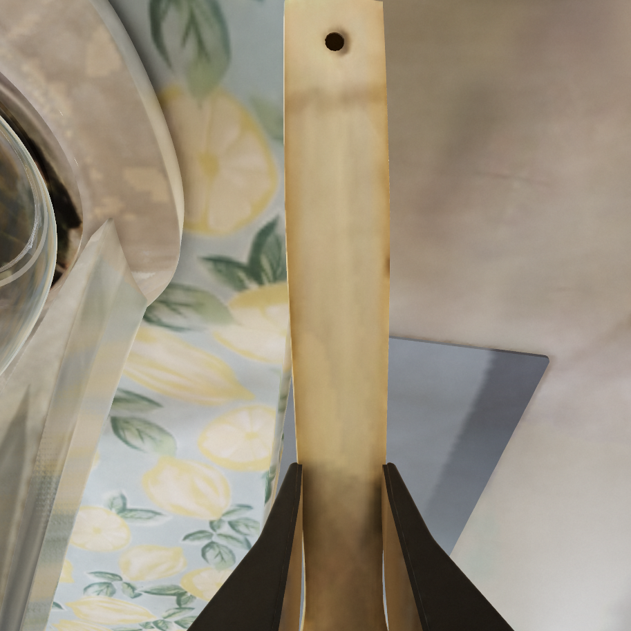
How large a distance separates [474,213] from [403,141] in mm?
204

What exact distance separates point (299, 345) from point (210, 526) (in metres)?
0.42

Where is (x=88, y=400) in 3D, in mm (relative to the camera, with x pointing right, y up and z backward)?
(-88, -33, -248)

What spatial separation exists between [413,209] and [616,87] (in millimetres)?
391

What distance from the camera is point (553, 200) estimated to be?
1.15 meters

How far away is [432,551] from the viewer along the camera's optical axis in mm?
122

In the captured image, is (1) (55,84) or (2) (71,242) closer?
(1) (55,84)

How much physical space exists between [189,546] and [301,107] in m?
0.49

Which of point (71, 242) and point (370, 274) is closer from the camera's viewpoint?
point (370, 274)

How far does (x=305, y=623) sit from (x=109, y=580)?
1.757 ft

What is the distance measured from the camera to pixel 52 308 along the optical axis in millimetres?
233

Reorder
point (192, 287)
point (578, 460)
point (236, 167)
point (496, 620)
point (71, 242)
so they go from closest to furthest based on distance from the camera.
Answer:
point (496, 620) → point (71, 242) → point (236, 167) → point (192, 287) → point (578, 460)

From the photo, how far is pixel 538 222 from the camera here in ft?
3.90

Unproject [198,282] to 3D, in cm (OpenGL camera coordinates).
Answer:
(-6.6, 1.9, -35.6)

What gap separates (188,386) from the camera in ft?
1.37

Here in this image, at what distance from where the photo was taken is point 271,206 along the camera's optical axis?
1.045 feet

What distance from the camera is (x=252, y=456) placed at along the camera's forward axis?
18.30 inches

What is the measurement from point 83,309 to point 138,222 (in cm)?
5.8

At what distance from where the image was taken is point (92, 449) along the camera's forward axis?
262 millimetres

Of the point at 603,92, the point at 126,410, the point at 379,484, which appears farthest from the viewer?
the point at 603,92

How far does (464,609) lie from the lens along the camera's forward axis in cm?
10.8

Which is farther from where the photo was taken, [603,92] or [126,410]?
[603,92]

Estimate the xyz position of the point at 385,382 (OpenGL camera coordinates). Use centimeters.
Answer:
(1.7, -1.7, -15.6)
